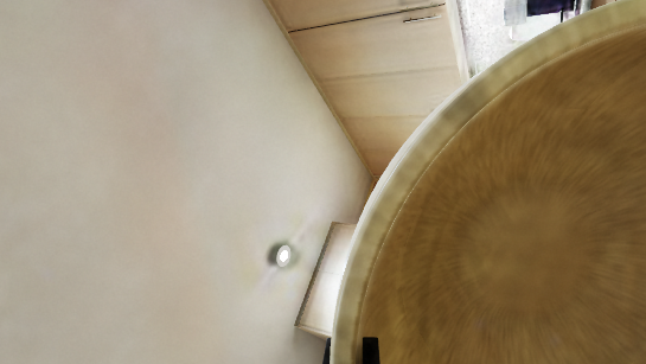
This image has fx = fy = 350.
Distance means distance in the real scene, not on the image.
How far is it from the point at (531, 87) over to the point at (44, 224)? Round it. Tell me briefly. Answer: 161 cm
Distance from camera: which is greater, the point at (531, 87) or the point at (345, 311)? Tell me briefly. Answer: The point at (531, 87), I'd say.
Estimate, in the real 3D scene, the distance from the point at (640, 209) to the point at (574, 93). Round it. Tell me briefly. Answer: Straight line: 11 cm.
What's the camera's distance to the point at (574, 93)? Round it. Tell me briefly. Answer: Depth: 18 cm.
Depth reading at the point at (532, 89)? Round it. Tell me briefly. Answer: I'd estimate 17 cm.
How far away does the point at (456, 212) sit from the point where this was shot? Round it. Tell me briefly. Answer: Looks like 23 cm.
Work out how far the point at (44, 224) is from the camera's viewpoint. Round it. Tell me briefly. Answer: About 136 cm from the camera.
Checking: how far is the point at (640, 209) from my camera right now? Round it. Tell me briefly. Answer: 22 cm or so.
